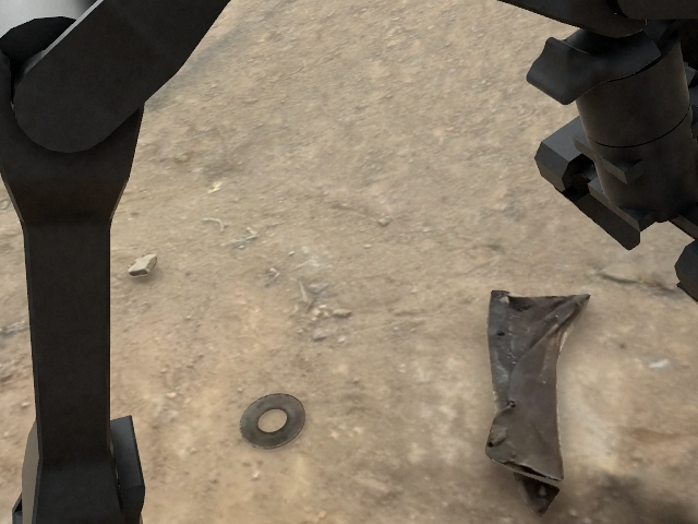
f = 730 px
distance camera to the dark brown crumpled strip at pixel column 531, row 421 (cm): 54.9
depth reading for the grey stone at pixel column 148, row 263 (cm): 78.7
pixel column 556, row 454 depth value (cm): 52.0
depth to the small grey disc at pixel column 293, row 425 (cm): 59.7
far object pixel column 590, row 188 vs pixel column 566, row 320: pixel column 566, row 320
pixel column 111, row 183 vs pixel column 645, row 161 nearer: pixel column 111, row 183
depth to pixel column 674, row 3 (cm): 33.6
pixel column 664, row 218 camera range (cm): 43.6
